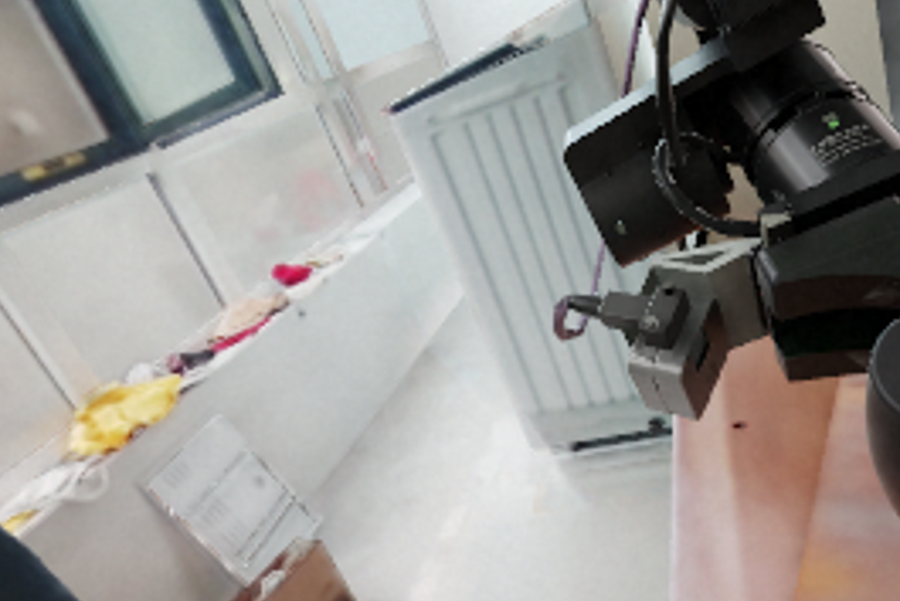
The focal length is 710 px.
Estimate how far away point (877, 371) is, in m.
0.210
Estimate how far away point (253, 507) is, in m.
1.802
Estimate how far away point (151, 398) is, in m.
1.719
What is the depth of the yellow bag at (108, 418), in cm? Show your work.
Physical span ~ 23.9 cm
Edge pixels: (71, 424), (169, 409)
Span in the image = sqrt((169 - 71)**2 + (424 - 409)**2) = 99 px
Distance from the camera = focal length * physical span / span in the image = 710 * 23.9 / 99 = 171.4 cm
